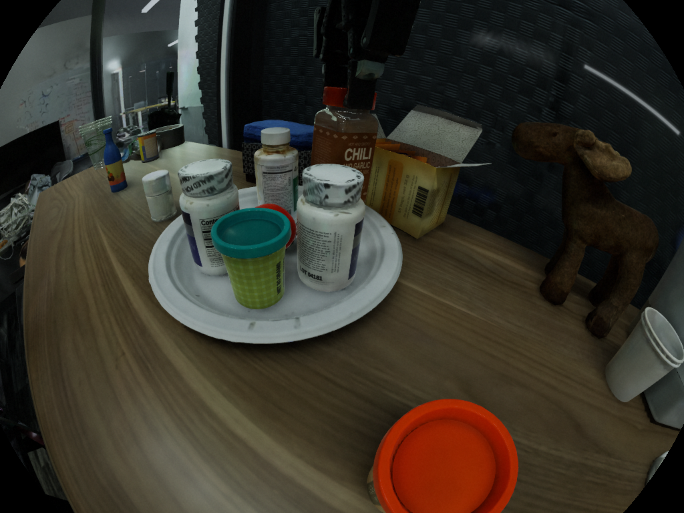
What's nearer the camera in this picture, the white bottle at pixel <324, 234> or the tin can at pixel <150, 155>? The white bottle
Say whether the brown moose plush at pixel <586, 216> sits closer to the lens than the surface at <337, 459> does. Reply YES or NO. NO
does the camera sit more than 20 centimetres from the surface at <394, 11>
Reply YES or NO. NO
The surface at <514, 334> and the surface at <503, 262>: which of them is farther from the lens? The surface at <503, 262>
Is the surface at <444, 467> further away from the camera than the surface at <75, 305>? Reply YES or NO. NO
